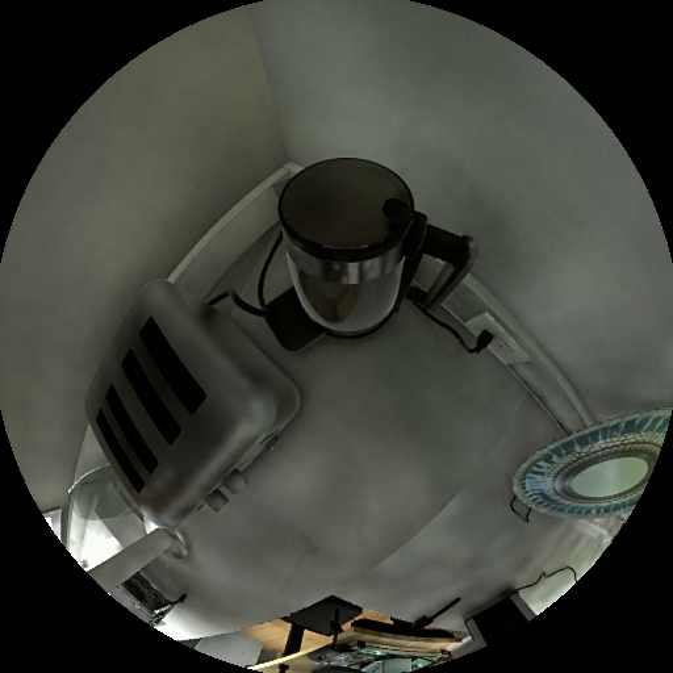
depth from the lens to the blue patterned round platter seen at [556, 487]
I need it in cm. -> 25.0
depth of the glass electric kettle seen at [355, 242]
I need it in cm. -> 16.9
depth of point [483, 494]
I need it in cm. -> 34.2
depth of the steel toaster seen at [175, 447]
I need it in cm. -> 20.2
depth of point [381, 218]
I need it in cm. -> 17.1
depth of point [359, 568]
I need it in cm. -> 32.6
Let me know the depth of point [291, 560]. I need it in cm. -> 33.6
